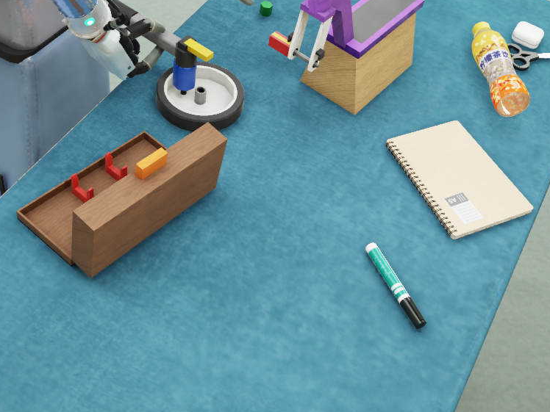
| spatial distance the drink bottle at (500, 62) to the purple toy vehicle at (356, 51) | 0.30 metres |
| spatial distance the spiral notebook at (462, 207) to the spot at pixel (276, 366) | 0.41 metres |
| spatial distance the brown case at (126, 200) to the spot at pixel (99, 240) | 0.06 metres |
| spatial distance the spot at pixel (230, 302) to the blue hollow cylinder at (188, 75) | 0.39 metres |
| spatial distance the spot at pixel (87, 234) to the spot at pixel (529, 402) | 1.36 metres |
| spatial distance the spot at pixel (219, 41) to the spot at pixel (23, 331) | 0.64 metres |
